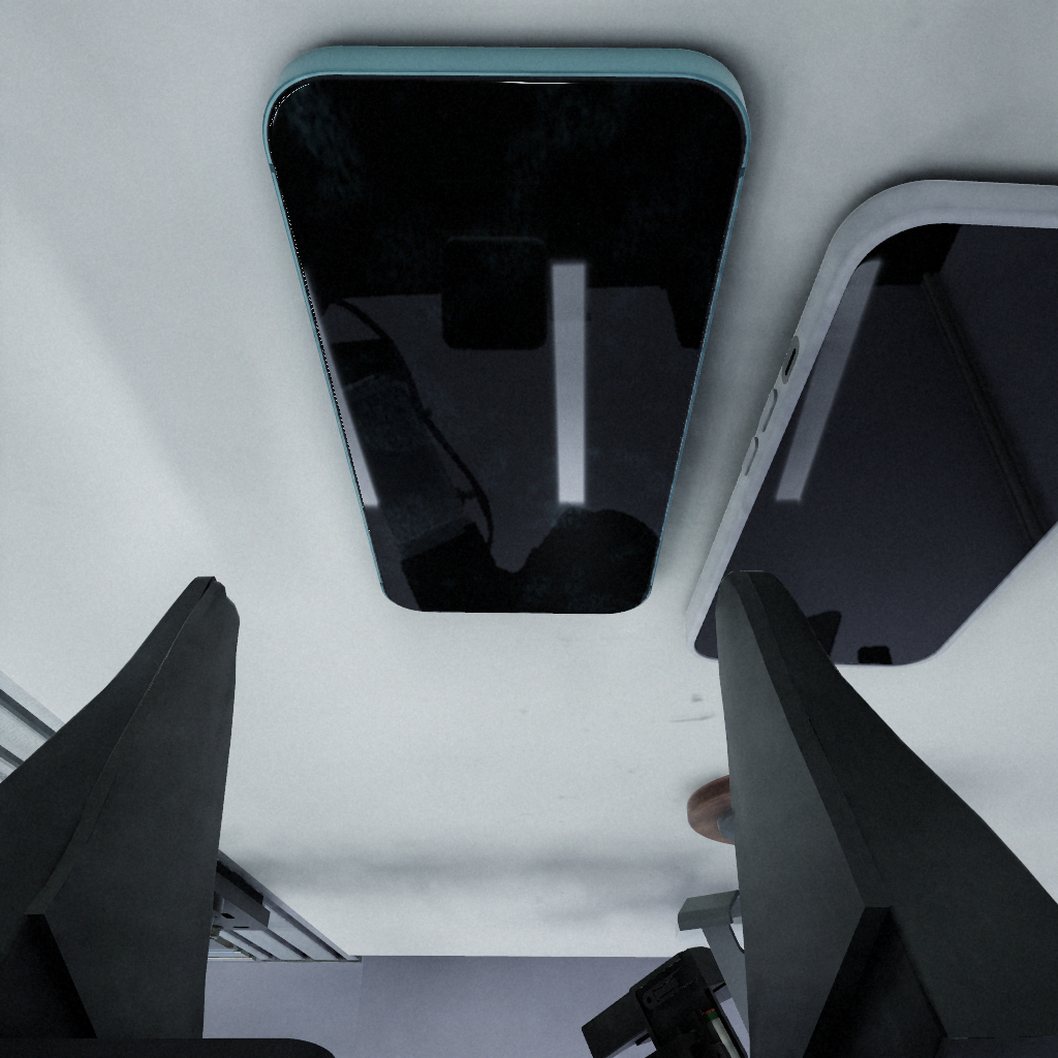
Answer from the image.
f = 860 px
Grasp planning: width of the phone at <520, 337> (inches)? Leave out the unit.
2.8
